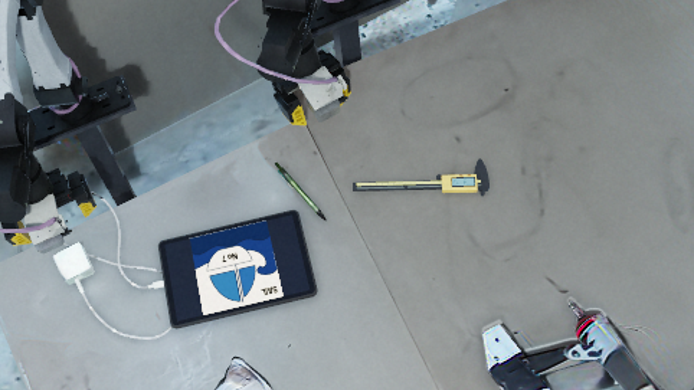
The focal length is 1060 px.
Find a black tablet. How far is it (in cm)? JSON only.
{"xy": [203, 262], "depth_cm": 181.0}
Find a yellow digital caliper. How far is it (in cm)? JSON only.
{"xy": [445, 182], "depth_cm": 183.3}
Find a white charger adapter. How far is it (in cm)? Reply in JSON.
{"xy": [66, 265], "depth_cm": 182.4}
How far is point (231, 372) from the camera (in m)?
1.71
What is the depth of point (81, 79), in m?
1.89
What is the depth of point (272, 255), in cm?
180.3
